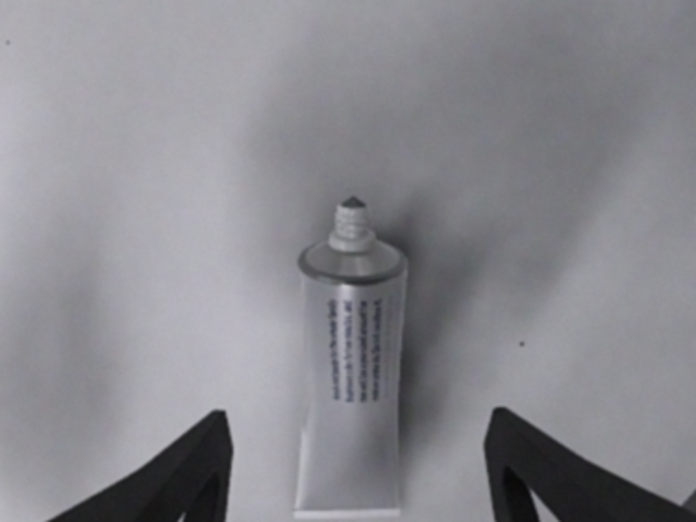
measured depth of the silver toothpaste tube at pixel [354, 443]: 151 mm
range to the spot at pixel [15, 408]: 176 mm
real distance the spot at pixel [15, 408] to the silver toothpaste tube at pixel [354, 443]: 182 mm
the spot at pixel [571, 508] camera depth: 58 mm
depth at the spot at pixel [191, 176]: 146 mm
the spot at pixel [463, 154] z distance from camera: 146 mm
